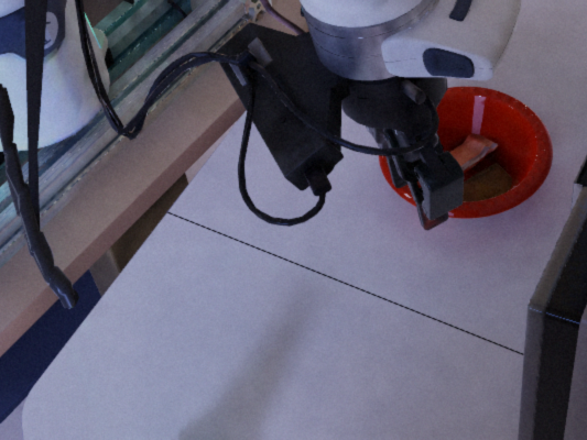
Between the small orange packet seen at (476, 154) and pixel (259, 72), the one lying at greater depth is the small orange packet seen at (476, 154).
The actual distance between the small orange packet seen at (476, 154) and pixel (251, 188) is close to 208 millimeters.
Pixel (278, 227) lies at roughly 1016 millimeters from the camera.
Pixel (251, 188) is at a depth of 1048 millimeters.
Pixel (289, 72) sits 722 millimeters from the camera.
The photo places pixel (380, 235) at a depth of 998 millimeters.
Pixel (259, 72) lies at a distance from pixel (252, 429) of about 312 millimeters.
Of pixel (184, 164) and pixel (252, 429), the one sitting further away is pixel (184, 164).
